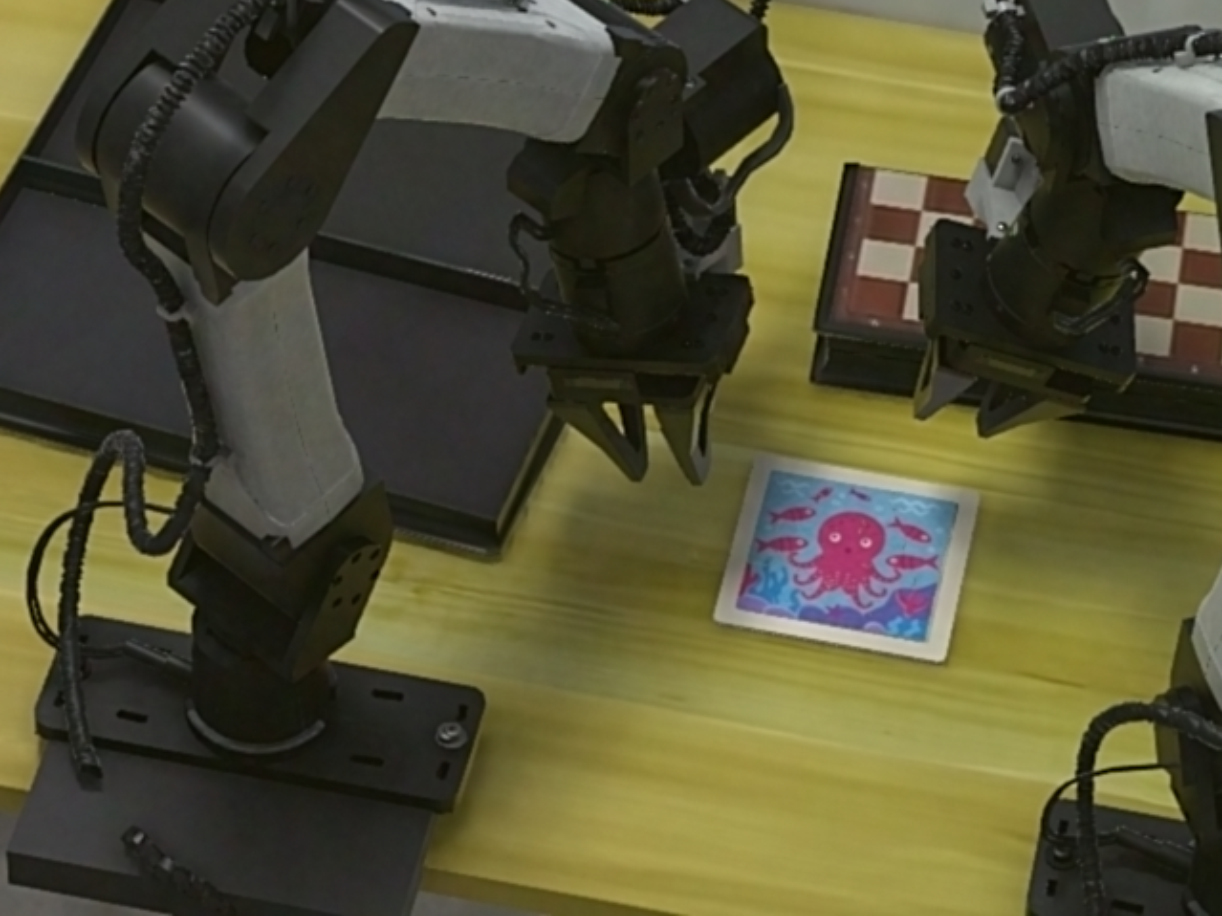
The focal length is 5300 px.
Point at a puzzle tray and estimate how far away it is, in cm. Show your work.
Location: (851, 639)
Edge pixels: (734, 538), (961, 579)
Apparent size = sqrt((961 - 734)^2 + (579 - 538)^2) = 231 px
Physical size ≈ 11.0 cm
Depth = focal length * physical size / apparent size = 5300 * 11.0 / 231 = 252.4 cm
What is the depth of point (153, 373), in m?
2.606
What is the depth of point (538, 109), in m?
2.294
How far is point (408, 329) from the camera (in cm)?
263.6
